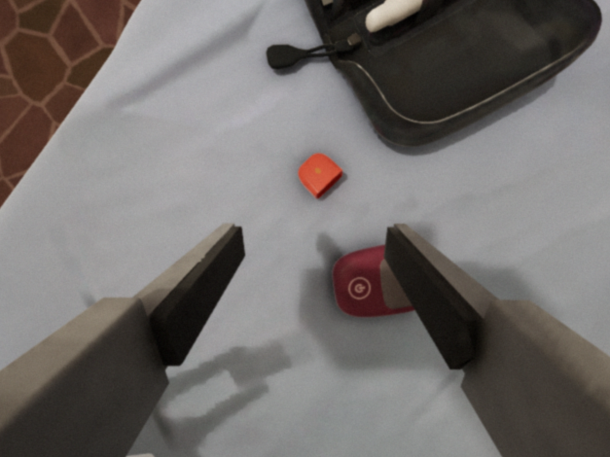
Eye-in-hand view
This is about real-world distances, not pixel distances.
Q: How far does point (354, 41) sit from point (441, 109)?
A: 82 millimeters.
Q: How far away from the viewer does the red cap near (320, 168) sit?
A: 162 millimeters.
Q: Give me the range from the camera to point (79, 331).
A: 32 millimeters.
Q: Measure point (551, 10) to the red cap near (320, 168), straight line.
A: 199 millimeters.
Q: How far off is point (412, 26) from whoever took this picture?
A: 169 millimeters.
Q: How much distance separates the camera from point (441, 109)?
A: 164 millimeters.
Q: Figure out whether point (187, 266) or point (499, 26) is nearer the camera.
A: Point (187, 266).
